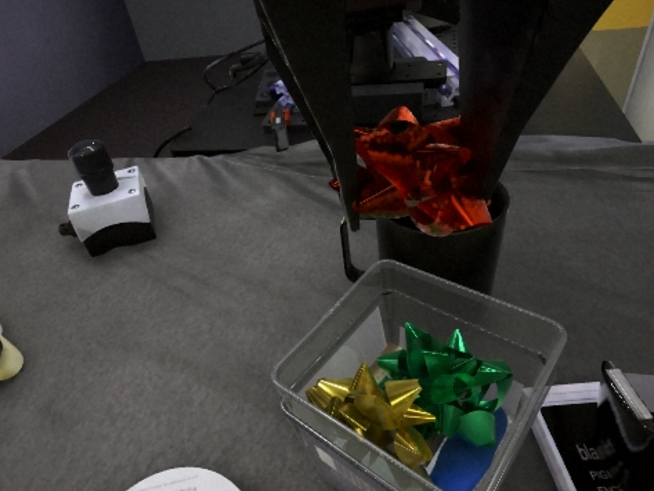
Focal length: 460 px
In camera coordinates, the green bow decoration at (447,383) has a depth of 21.7 cm.
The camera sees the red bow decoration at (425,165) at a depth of 15.6 cm.
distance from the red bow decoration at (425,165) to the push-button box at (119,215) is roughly 38.1 cm
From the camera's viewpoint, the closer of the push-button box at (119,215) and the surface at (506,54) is the surface at (506,54).
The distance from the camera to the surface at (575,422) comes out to 26.5 cm.
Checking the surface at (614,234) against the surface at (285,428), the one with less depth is the surface at (285,428).
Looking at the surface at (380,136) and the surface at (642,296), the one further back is the surface at (642,296).
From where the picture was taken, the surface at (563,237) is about 41.5 cm away.
